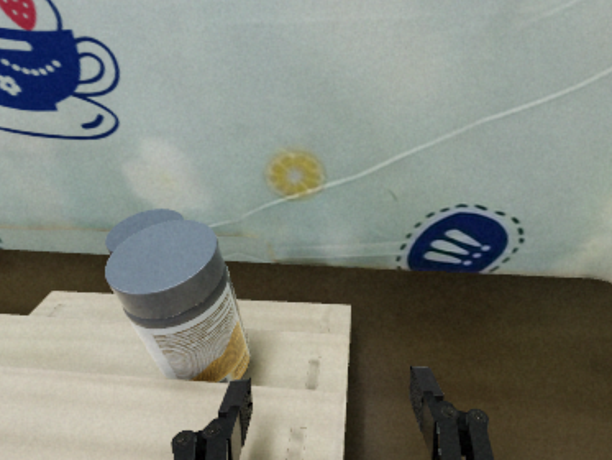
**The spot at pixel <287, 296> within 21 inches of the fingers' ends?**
yes

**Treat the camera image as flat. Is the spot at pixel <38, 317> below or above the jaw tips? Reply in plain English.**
In the camera image, the spot at pixel <38, 317> is above the jaw tips.

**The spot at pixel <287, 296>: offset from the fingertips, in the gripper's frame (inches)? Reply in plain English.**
It's 1.7 inches left, 2.8 inches down and 8.6 inches forward.

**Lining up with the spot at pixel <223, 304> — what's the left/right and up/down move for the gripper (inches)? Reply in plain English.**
About 2.3 inches left and 0.8 inches up.

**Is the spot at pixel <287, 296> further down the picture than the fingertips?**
No.

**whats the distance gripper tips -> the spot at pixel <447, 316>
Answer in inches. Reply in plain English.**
The spot at pixel <447, 316> is 9.4 inches away.

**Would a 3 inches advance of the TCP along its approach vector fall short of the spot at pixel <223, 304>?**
no

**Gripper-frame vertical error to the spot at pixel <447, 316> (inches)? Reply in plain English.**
It's 3.2 inches down.

